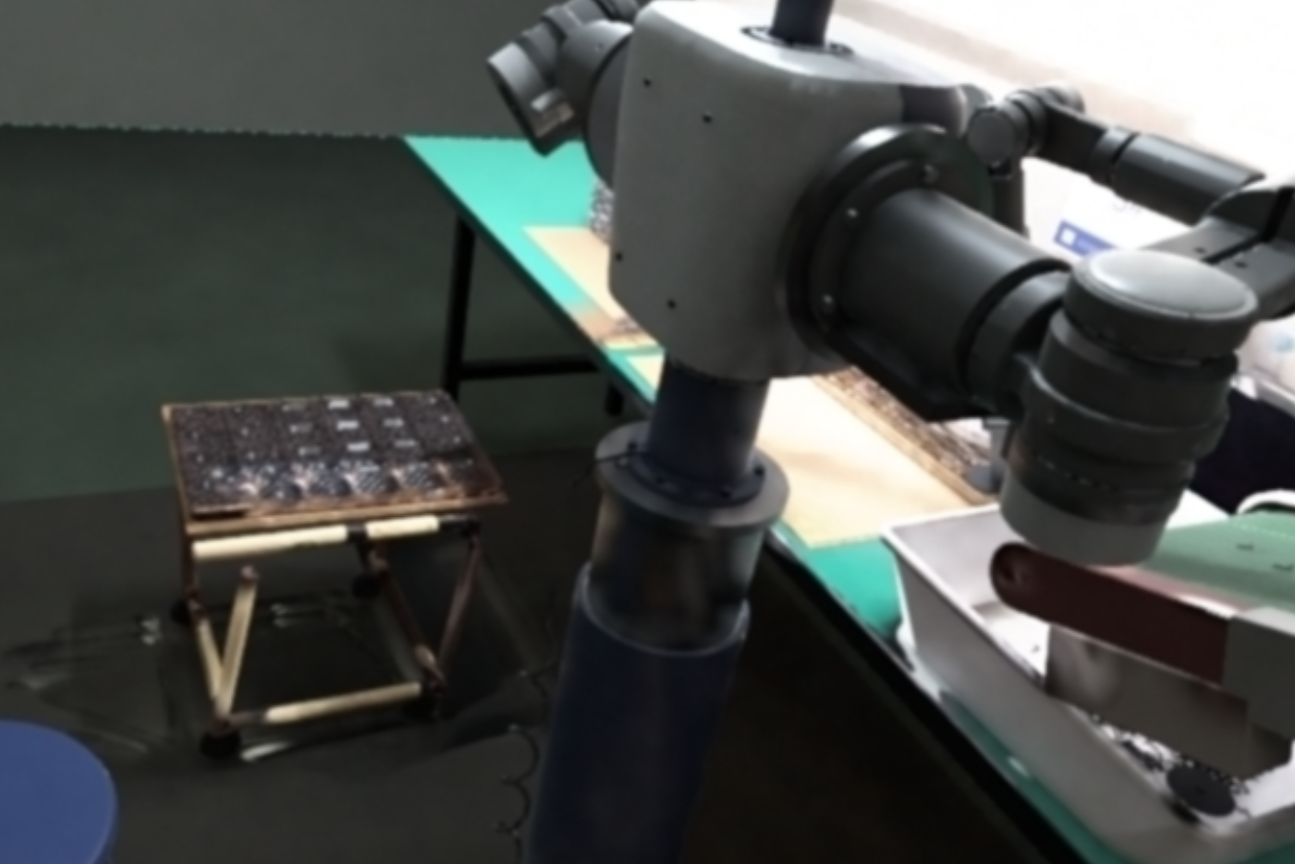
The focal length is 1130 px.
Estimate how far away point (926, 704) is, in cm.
115.6
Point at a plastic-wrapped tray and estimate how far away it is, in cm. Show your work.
Location: (382, 458)
Opposite edges: (179, 465), (475, 439)
Apparent size = sqrt((475 - 179)^2 + (465 - 439)^2) = 297 px
Physical size: about 48.1 cm
Distance from the camera = focal length * physical size / apparent size = 1130 * 48.1 / 297 = 183.0 cm
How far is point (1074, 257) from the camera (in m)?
1.76
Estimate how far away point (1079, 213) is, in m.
1.75
